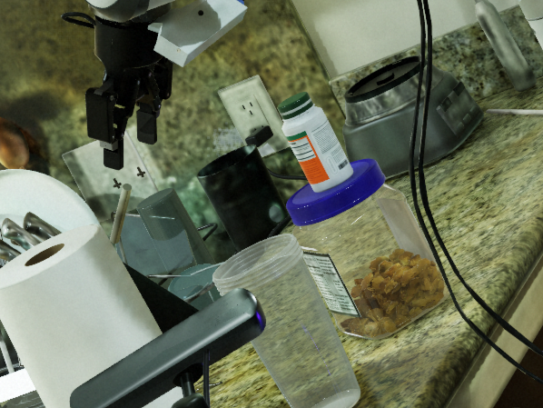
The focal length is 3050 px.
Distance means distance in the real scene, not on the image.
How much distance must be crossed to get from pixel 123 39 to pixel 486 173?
801mm

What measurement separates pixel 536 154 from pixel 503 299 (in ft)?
1.523

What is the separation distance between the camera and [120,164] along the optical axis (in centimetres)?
324.3

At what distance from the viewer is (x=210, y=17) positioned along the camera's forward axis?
3178mm

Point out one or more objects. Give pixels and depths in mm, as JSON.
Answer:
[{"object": "clear tall cup", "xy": [291, 343], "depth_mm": 3180}, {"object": "small bottle", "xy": [330, 168], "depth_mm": 3378}, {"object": "grey long handled utensil", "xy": [518, 72], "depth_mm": 4124}]

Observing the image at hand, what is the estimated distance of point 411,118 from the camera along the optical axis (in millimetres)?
3996

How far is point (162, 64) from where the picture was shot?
10.741 feet

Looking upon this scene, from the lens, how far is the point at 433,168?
3.988 metres

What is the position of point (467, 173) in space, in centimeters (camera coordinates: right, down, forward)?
(24.9, -3.9, 388.6)

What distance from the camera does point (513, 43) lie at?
13.534 ft

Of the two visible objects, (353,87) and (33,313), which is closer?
(33,313)

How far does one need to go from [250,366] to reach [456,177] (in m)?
0.485

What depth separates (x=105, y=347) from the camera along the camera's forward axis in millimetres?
3182

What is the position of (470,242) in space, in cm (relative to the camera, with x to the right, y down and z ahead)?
(23.4, 4.5, 358.7)

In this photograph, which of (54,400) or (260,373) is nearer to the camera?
(54,400)

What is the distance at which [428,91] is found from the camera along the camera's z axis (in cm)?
292.6

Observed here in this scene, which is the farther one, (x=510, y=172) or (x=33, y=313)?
(x=510, y=172)

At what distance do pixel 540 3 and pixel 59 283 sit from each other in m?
0.699
